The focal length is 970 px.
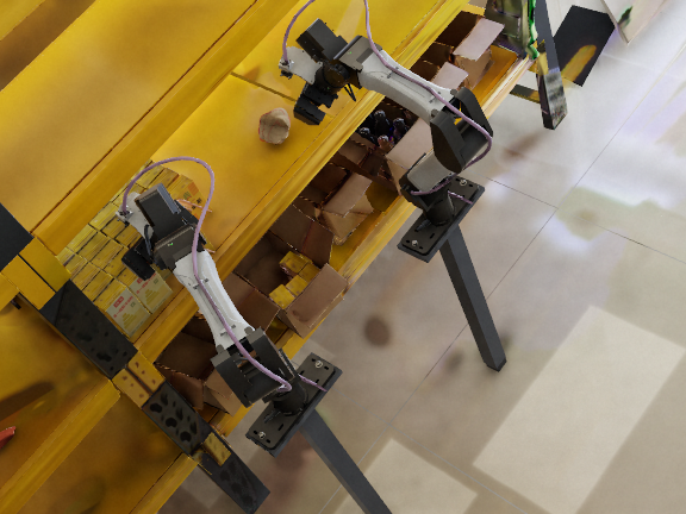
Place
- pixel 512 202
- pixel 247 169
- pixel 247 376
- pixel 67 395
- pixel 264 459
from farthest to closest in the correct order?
1. pixel 512 202
2. pixel 264 459
3. pixel 247 169
4. pixel 67 395
5. pixel 247 376

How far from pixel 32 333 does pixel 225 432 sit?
0.499 m

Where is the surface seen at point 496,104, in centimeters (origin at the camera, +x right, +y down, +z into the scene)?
(41.1, -41.1, 260.7)

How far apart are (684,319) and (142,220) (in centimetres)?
143.1

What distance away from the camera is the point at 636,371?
2.403 meters

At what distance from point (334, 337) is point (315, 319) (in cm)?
61.0

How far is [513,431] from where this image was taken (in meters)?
2.413

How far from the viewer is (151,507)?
2183 millimetres

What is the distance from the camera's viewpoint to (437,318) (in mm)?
2673

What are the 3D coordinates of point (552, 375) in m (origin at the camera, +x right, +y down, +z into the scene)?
(0.532, 0.302, 2.468)

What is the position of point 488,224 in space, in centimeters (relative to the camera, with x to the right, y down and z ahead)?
(42.1, -9.5, 280.4)

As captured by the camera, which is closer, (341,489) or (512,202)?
(341,489)

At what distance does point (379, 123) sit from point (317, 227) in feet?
1.236

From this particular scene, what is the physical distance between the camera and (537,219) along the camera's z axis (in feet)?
9.056

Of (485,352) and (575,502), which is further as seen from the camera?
(485,352)

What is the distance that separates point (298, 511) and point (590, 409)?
77.4 centimetres

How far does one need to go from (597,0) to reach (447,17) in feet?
3.631

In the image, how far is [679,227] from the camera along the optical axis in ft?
8.533

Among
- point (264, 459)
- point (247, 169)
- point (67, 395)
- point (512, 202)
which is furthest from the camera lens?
point (512, 202)

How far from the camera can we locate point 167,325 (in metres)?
1.987

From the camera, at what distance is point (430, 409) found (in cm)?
251.8

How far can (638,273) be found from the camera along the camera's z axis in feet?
8.399

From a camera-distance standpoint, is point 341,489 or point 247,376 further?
point 341,489
